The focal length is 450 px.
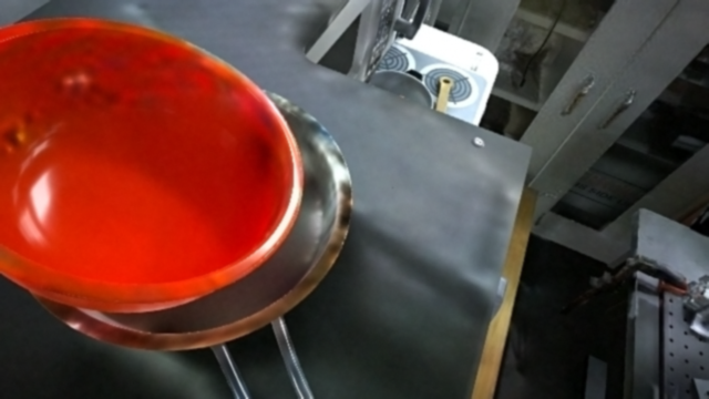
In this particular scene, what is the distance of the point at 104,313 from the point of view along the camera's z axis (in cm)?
16.3

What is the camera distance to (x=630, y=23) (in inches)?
41.55

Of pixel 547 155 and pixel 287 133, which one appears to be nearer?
pixel 287 133

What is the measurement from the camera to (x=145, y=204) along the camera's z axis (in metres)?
0.184

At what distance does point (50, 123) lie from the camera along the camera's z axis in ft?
0.570

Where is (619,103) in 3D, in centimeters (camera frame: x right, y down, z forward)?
(70.0, -25.3, 117.9)

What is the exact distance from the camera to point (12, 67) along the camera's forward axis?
152mm

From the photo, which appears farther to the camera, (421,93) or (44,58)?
(421,93)

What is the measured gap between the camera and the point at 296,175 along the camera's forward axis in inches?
6.69

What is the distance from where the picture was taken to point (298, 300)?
0.156 metres

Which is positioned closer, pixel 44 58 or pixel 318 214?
pixel 44 58

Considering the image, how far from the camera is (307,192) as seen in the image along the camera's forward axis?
0.685 ft

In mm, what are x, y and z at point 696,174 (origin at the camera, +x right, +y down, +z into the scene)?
(981, -72, 1283)

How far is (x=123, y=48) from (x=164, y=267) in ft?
0.285

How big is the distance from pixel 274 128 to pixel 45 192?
8.8 centimetres

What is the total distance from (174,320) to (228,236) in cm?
3.8

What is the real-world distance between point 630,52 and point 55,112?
1268 mm
